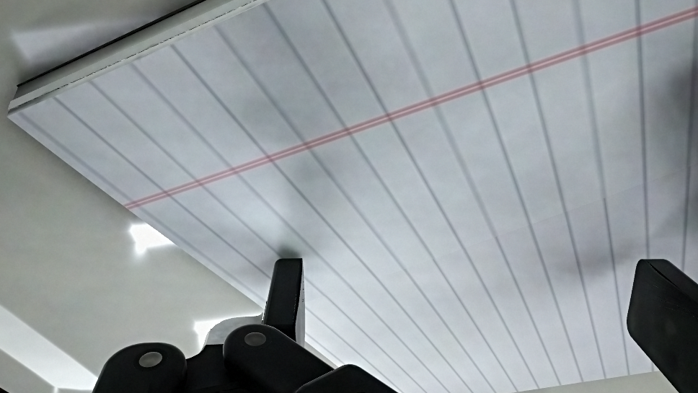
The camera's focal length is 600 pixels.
In this picture, how far from the camera is the spot at pixel 213,296?
=> 0.187 m
Depth of the spot at pixel 72,94 from the viewer?
=> 0.106 m
How distant is the spot at pixel 213,296 from the spot at pixel 112,112?
=> 0.090 m
Tell me: the spot at pixel 29,48 or the spot at pixel 151,332, which is nearer the camera?
=> the spot at pixel 29,48
distance the spot at pixel 151,332 and the spot at pixel 72,94
=> 0.121 m
Next, the distance between the spot at pixel 272,119 and the spot at pixel 193,7.
=> 0.024 m
What distance is the spot at pixel 272,119 from the camera at?
=> 0.114 m
